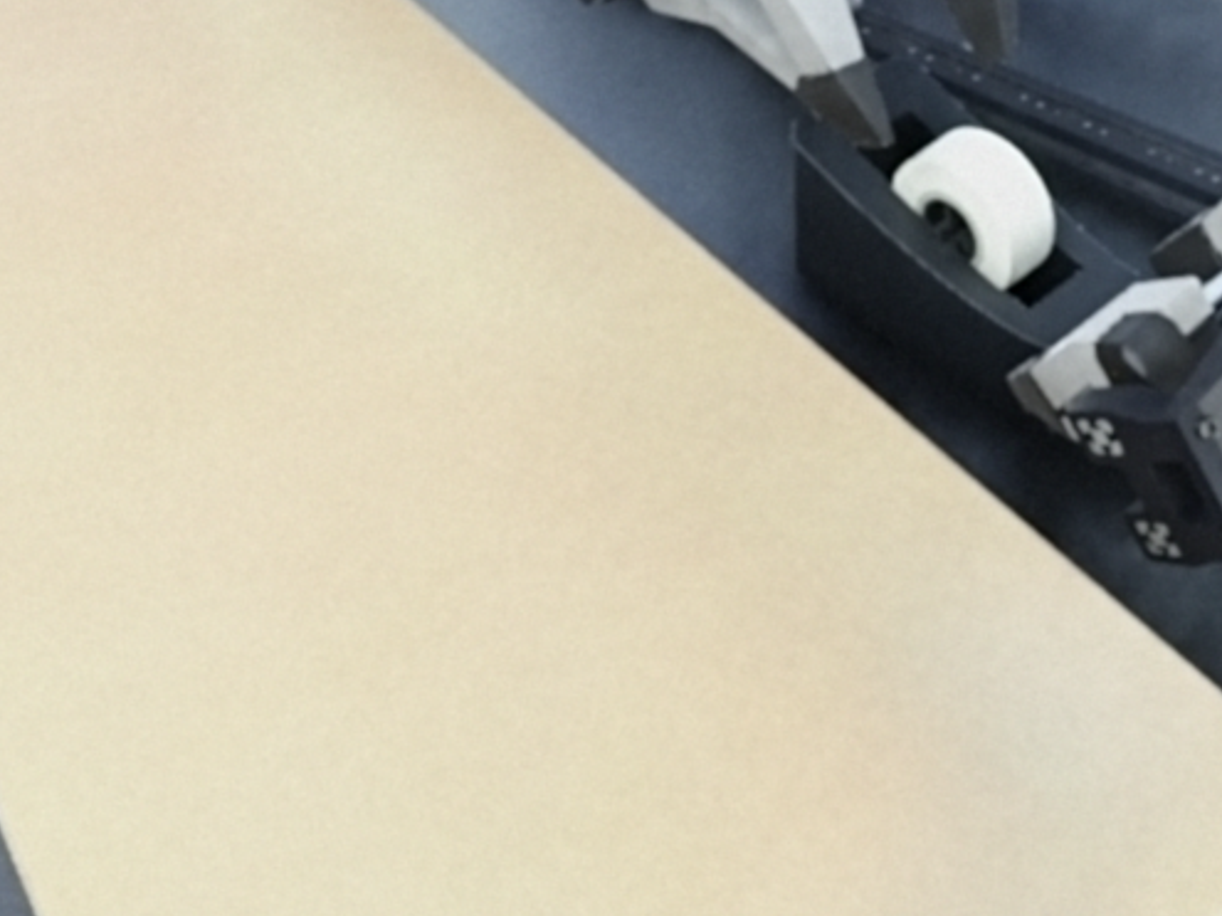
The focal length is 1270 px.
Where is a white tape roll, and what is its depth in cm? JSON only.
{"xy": [941, 186], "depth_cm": 39.0}
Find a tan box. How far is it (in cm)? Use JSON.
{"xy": [448, 890], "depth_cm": 21.4}
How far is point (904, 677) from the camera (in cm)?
22.4
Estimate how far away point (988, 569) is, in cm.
23.4
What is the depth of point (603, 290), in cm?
28.8
